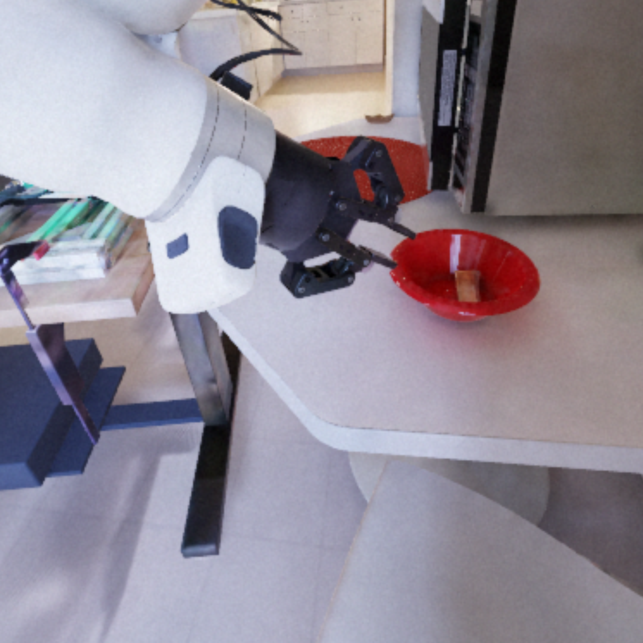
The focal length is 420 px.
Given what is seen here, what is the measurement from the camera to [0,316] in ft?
1.63

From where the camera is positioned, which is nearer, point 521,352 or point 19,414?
point 521,352

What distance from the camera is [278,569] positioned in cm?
100.1

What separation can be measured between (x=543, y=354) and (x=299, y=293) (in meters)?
0.25

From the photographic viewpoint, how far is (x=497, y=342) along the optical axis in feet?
1.39

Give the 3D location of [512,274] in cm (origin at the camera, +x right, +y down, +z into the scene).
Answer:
(20.2, -6.1, 44.3)

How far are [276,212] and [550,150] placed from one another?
426 millimetres

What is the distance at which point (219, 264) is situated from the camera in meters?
0.19

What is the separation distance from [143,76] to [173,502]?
3.632 feet

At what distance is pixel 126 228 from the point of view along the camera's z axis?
1.942 feet

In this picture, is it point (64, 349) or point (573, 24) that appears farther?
point (64, 349)

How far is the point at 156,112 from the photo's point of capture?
0.553 ft

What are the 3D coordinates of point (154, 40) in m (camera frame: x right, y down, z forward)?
(-0.088, -0.150, 0.187)

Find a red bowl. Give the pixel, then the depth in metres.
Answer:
[435,283], 0.491 metres

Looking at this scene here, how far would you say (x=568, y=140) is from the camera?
0.47 meters

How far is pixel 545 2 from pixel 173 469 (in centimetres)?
121.2

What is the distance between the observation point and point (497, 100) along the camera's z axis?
0.45 metres
